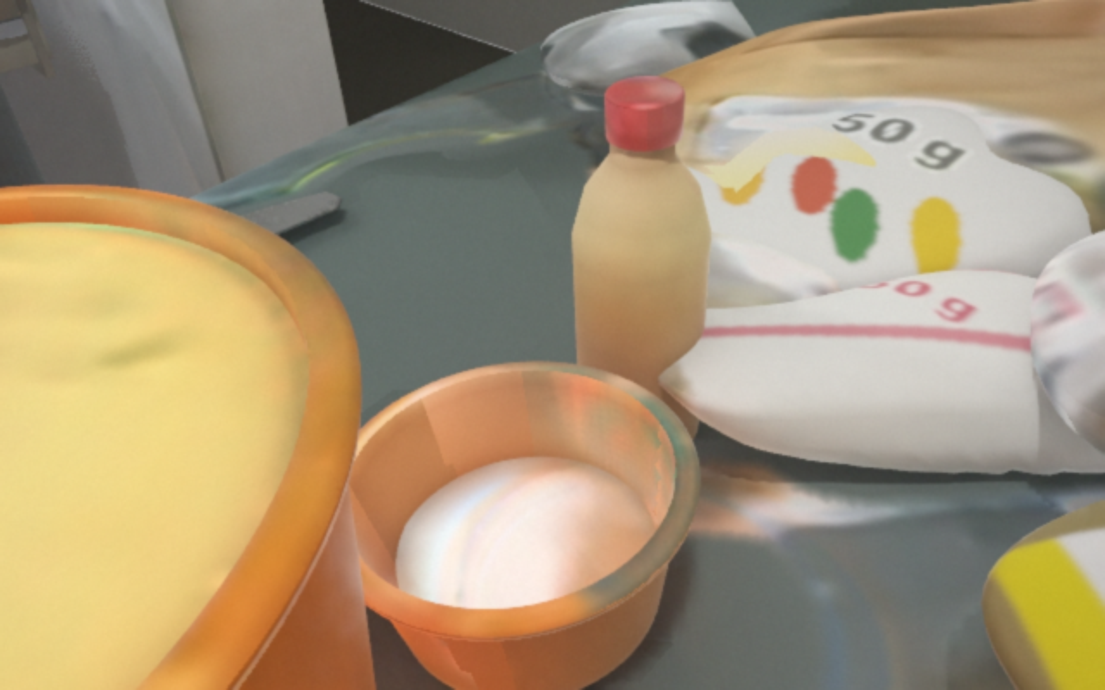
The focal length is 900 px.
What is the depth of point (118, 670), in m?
0.121
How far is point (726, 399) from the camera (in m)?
0.345
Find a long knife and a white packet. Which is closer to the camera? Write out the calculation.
Long knife: at (301, 211), depth ~ 55.8 cm
White packet: at (974, 375), depth ~ 34.6 cm
Depths: 34.6 < 55.8
Closer to the camera: white packet
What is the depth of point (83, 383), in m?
0.165
